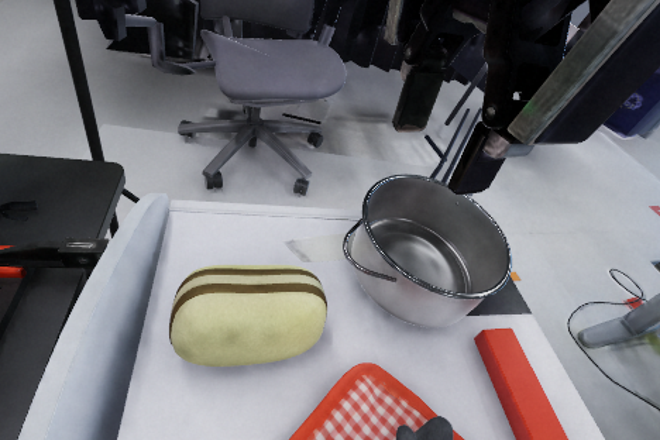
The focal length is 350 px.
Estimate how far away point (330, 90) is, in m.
1.299
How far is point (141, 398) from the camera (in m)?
0.186
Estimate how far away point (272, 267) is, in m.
0.215
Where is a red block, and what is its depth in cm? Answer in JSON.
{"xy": [518, 406], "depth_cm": 22.7}
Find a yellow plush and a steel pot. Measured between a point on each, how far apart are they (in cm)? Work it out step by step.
Yellow plush: pixel (215, 329), depth ≈ 17.8 cm
Steel pot: pixel (460, 254), depth ≈ 33.1 cm
Difference across the image ≈ 16.9 cm
Depth difference = 33.1 - 17.8 = 15.3 cm
Total distance = √(difference across the image² + depth difference²) = √(16.9² + 15.3²) = 22.8 cm
